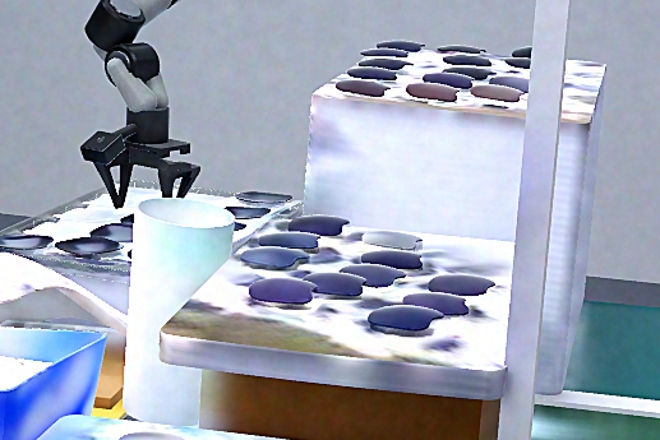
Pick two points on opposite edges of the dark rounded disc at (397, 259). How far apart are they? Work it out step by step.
Physical span ≈ 6.2 cm
Edges: (361, 259), (420, 259)
Apparent span = 420 - 361 = 59 px
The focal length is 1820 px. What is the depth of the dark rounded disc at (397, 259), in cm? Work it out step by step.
Distance = focal length · physical span / apparent span = 1820 · 6.2 / 59 = 191.3 cm
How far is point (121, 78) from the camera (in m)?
2.40
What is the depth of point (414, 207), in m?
2.13
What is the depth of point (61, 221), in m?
2.46
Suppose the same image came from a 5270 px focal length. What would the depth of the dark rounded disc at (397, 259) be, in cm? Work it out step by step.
Distance = focal length · physical span / apparent span = 5270 · 6.2 / 59 = 553.8 cm
